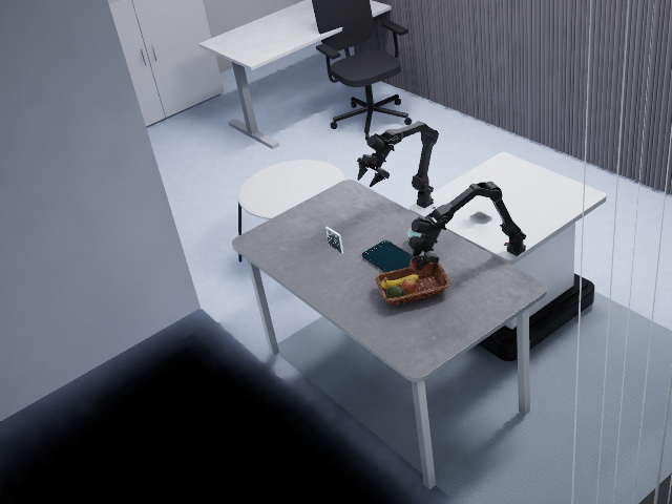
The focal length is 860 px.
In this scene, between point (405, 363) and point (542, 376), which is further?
point (542, 376)

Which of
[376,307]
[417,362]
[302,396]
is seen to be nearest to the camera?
[417,362]

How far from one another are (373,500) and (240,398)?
3.238 feet

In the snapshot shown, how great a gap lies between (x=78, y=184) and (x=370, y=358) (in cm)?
176.7

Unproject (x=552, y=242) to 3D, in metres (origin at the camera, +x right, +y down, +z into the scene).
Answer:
(1.087, -0.050, 4.290)

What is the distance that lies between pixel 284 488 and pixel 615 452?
1524 mm

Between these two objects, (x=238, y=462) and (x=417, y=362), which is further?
(x=238, y=462)

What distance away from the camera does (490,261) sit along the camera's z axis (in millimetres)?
3893

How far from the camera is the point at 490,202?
4279 millimetres

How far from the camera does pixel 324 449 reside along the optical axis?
4128mm

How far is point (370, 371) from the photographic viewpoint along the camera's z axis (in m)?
4.51

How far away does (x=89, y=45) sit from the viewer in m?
4.08

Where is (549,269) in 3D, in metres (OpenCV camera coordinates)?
(1.092, 0.089, 4.374)

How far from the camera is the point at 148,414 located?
176.85 inches

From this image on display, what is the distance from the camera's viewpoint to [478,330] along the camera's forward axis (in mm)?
3538

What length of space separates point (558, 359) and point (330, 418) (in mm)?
1207

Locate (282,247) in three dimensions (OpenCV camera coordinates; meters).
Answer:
(-0.261, -0.023, 4.218)

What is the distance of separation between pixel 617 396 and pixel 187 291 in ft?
8.08

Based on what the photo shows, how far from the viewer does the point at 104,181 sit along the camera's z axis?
4419mm

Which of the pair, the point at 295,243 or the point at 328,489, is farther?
the point at 295,243

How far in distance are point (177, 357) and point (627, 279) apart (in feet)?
8.43

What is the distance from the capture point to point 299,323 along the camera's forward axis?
4.91 meters

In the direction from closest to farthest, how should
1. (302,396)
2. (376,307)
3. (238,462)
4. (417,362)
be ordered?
(417,362) < (376,307) < (238,462) < (302,396)
